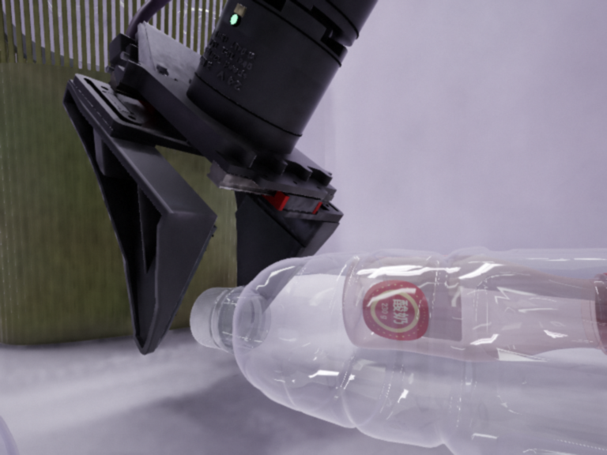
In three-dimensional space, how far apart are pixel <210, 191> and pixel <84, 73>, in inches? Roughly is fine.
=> 5 inches
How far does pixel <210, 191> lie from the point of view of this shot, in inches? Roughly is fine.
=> 12 inches
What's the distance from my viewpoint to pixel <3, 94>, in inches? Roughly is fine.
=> 10 inches
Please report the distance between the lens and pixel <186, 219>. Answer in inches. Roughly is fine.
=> 5 inches
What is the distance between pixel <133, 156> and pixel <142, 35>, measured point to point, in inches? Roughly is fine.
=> 4 inches
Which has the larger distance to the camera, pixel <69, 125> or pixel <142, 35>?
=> pixel <69, 125>
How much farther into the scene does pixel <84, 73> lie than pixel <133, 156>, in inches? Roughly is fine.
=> 5 inches
